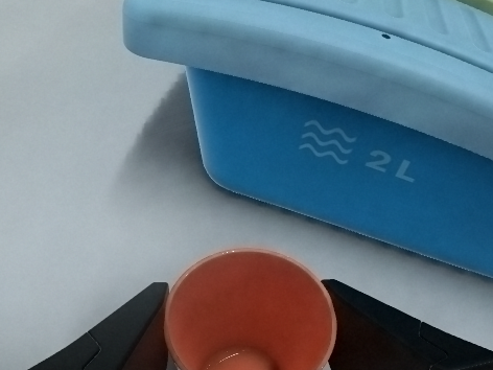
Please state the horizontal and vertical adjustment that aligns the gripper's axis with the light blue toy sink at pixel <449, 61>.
Right by 5.9 centimetres and up by 6.6 centimetres
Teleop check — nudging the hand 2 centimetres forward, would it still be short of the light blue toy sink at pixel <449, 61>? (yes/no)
No
